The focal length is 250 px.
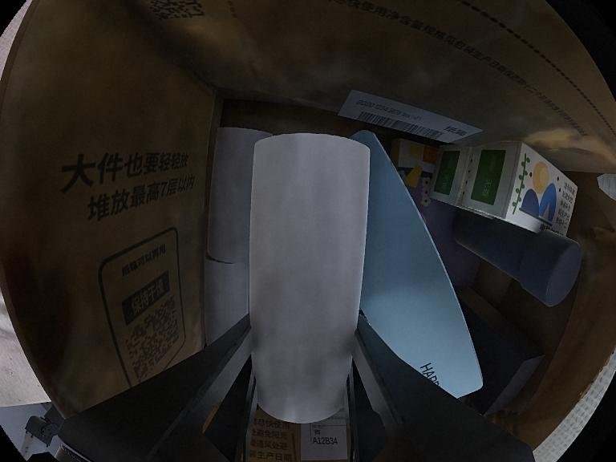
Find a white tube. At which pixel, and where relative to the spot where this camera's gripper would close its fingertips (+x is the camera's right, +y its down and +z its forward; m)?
[312, 344], offset (0.003, -0.005, -0.028)

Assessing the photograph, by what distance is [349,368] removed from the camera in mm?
80

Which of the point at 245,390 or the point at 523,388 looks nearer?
the point at 245,390

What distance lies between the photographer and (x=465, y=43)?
1.97 inches

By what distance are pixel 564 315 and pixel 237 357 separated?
8.64 inches

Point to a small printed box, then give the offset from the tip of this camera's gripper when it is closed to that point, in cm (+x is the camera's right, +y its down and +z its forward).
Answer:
[526,180], offset (12.8, -6.7, 0.8)

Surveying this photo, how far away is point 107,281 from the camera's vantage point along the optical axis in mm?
69

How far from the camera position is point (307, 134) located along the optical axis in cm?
6.2

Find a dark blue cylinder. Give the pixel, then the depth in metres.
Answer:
[535, 267], 0.104 metres

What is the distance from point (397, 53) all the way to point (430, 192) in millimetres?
147

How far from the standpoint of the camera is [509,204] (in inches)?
4.21

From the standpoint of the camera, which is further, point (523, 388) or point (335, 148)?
point (523, 388)

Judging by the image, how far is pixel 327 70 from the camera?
89mm

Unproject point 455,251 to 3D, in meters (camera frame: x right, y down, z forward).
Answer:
(0.143, 0.020, 0.213)

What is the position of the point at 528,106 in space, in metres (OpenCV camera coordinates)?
(0.093, -0.053, 0.067)

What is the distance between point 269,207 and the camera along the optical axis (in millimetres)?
68

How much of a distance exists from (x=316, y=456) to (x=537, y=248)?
0.192 meters

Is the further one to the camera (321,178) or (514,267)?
(514,267)

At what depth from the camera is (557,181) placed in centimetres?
10.4
